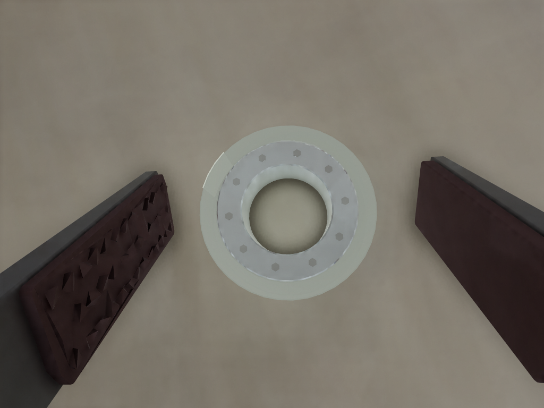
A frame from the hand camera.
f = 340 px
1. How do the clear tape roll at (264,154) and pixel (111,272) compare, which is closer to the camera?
pixel (111,272)
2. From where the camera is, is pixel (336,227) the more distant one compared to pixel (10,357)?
Yes
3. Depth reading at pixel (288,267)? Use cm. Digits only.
9.1
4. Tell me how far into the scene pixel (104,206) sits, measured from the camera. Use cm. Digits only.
7.4
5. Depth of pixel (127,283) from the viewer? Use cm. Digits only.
7.3
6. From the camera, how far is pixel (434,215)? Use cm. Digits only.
8.4
